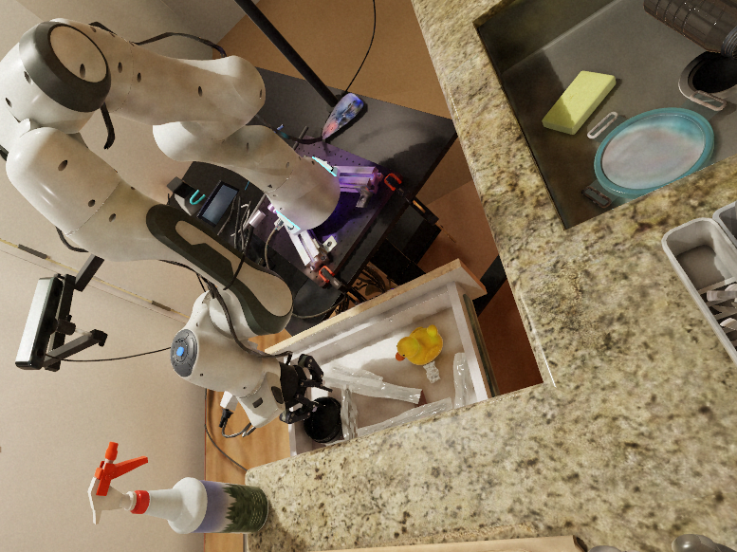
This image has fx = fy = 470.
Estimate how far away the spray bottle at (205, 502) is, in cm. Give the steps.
Physical size ≈ 8.0 cm
Edges: (205, 481), (205, 532)
Size in the image = 532 − 481 = 51 px
Depth = focal length × physical size / size in the image = 470 × 8.0 / 51 = 73.7 cm
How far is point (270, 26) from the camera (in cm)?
109.8
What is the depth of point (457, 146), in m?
1.928
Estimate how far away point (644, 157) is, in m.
0.771
